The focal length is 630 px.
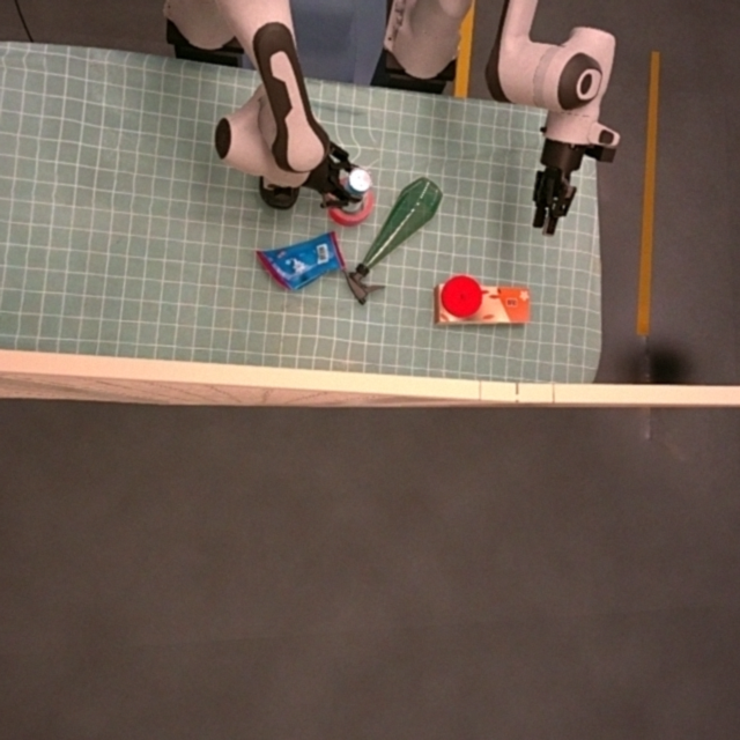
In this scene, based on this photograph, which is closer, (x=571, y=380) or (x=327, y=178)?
(x=327, y=178)

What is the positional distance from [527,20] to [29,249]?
1078 mm

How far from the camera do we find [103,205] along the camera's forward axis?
4.502 ft

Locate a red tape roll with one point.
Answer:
(356, 220)

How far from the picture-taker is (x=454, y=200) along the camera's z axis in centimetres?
152.0

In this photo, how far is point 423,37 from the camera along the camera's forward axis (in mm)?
1383

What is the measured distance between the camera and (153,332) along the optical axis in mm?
1375

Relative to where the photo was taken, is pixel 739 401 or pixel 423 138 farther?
pixel 423 138

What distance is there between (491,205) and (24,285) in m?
1.072

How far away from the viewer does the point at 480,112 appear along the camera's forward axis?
1.546 metres

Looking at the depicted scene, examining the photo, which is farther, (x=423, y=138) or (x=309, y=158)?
(x=423, y=138)

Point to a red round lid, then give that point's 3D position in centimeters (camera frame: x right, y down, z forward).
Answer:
(460,298), at (20.8, -16.3, 144.3)

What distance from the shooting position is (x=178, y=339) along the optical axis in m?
1.384

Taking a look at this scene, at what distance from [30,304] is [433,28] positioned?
1037mm

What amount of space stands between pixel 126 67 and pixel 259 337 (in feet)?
2.184

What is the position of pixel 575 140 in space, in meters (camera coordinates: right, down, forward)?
(0.361, -0.404, 1.107)

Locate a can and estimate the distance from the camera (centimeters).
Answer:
[353,185], 131.3 centimeters

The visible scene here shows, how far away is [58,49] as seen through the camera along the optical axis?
54.13 inches

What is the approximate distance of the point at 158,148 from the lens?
4.597ft

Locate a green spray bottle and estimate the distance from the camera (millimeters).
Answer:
(414, 205), 1403 millimeters

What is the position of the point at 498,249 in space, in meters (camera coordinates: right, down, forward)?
(0.314, -0.294, 1.533)
